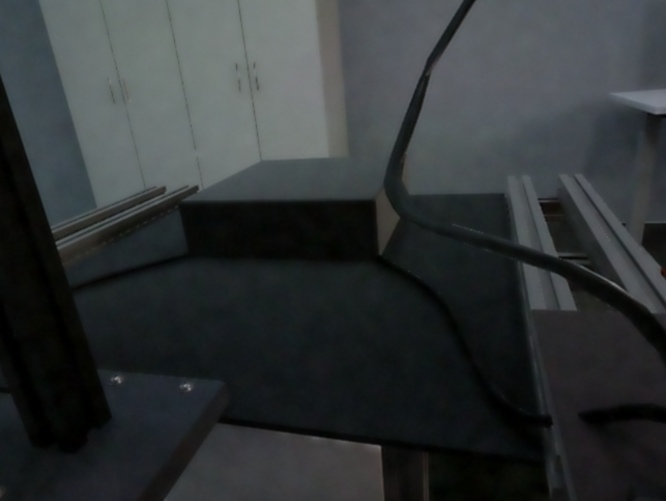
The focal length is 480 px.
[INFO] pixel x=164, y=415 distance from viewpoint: 0.275 m
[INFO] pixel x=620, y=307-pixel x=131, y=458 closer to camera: pixel x=620, y=307
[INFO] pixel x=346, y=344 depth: 0.359 m
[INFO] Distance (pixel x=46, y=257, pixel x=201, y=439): 0.130 m
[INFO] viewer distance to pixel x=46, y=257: 0.234 m
